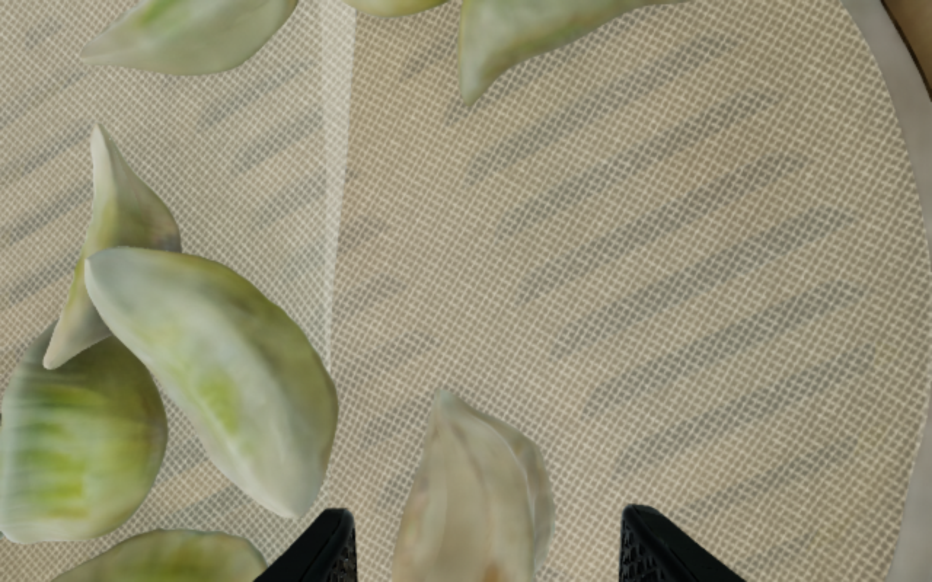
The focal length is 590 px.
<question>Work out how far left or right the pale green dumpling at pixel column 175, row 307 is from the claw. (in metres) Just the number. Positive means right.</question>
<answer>-0.06</answer>
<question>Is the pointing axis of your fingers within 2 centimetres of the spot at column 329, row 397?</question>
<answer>Nope</answer>
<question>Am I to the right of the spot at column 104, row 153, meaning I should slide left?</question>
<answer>Yep</answer>
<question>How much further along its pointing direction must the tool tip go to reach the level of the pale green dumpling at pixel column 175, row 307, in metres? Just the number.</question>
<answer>0.01</answer>
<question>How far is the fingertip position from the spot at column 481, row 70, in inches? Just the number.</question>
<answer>4</answer>
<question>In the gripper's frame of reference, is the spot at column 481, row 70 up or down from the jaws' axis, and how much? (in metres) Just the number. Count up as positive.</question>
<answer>0.09</answer>
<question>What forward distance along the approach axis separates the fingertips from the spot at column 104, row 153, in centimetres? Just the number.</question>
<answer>3</answer>
